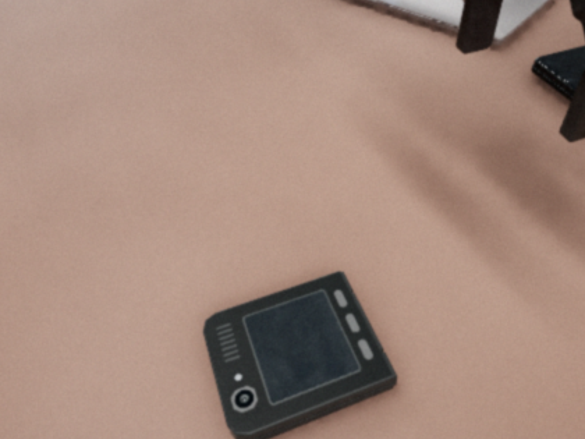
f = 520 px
| which farther pixel (315, 219) or the small black gadget at (266, 351) | pixel (315, 219) |
| which farther pixel (291, 99) or pixel (148, 329) | pixel (291, 99) |
| which farther pixel (263, 432) or pixel (424, 268) | pixel (424, 268) |
| line length pixel (315, 219) to the small black gadget at (266, 351) | 11 centimeters |
